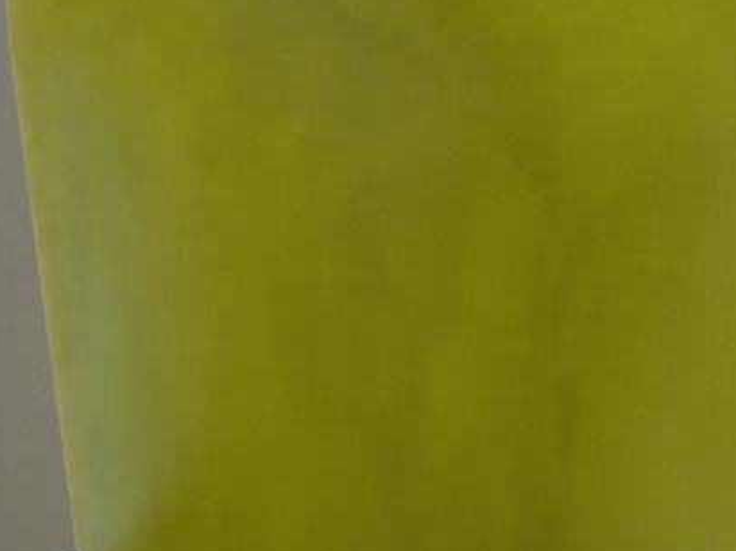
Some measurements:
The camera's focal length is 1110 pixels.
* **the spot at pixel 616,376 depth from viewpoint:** 4.5 centimeters
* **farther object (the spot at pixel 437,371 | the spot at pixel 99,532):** the spot at pixel 99,532
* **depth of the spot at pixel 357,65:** 4.2 centimeters
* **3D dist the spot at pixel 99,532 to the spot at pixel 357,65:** 3.7 centimeters
